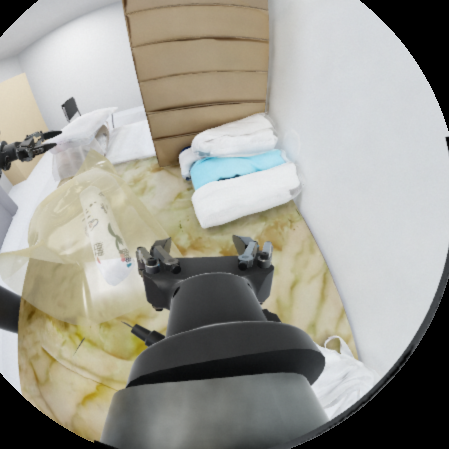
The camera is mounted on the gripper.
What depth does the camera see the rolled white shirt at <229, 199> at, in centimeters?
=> 33.2
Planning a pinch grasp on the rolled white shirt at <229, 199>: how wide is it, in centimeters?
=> 8.1
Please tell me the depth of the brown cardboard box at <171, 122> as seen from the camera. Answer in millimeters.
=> 414
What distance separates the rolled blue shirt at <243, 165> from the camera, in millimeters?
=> 397
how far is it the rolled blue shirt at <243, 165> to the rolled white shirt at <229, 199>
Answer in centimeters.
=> 11.3
